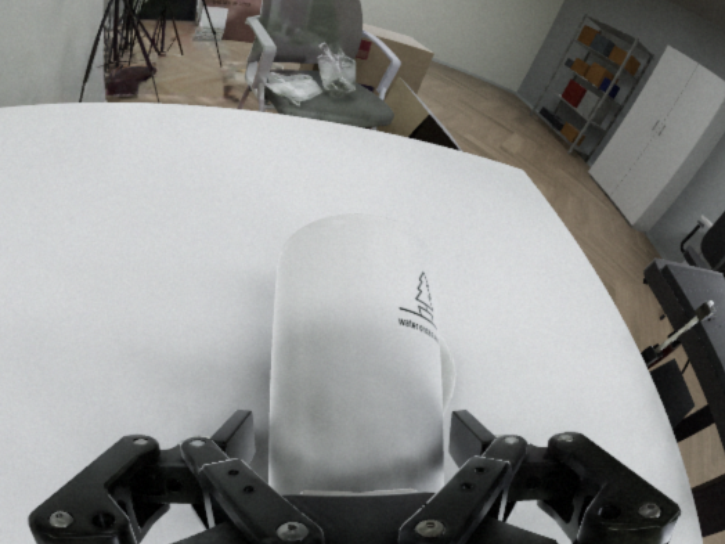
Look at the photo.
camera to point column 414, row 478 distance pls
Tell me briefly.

10 centimeters, roughly.

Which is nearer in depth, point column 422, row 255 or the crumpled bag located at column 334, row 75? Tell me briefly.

I'd say point column 422, row 255.

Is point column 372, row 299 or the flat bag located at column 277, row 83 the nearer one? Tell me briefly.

I'd say point column 372, row 299.

